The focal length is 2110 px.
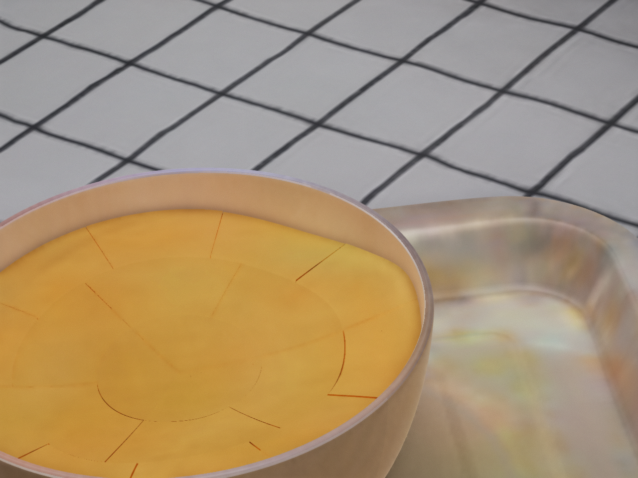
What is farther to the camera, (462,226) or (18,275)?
(462,226)

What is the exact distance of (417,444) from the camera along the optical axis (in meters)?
0.517

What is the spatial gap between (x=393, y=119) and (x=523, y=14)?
83 millimetres

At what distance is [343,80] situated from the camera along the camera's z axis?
67.8 cm

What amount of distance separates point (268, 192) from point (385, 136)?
0.449ft

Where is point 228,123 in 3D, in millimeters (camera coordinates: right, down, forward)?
(-28, -36, 658)

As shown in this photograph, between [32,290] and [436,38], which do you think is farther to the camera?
[436,38]

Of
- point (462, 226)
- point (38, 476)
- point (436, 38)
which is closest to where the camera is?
point (38, 476)

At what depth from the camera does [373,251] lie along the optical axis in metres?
0.500

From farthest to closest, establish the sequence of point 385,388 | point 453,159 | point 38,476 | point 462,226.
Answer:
point 453,159 > point 462,226 > point 385,388 > point 38,476

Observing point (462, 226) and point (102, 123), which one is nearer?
point (462, 226)

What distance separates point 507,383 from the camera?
0.536 m

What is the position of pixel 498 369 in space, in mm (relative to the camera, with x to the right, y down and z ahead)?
(46, 33, 541)

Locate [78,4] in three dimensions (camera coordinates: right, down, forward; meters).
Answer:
(-0.083, -0.081, 0.731)

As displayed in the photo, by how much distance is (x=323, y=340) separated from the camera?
0.481m

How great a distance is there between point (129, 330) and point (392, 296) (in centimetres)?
6.2

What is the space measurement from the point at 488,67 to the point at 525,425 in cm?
18.9

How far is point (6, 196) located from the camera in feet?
2.062

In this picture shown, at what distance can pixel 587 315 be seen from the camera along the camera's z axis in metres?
0.559

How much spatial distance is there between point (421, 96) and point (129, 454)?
24.5cm

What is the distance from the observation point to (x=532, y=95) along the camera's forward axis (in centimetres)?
66.3

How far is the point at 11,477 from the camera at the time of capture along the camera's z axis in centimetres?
43.4
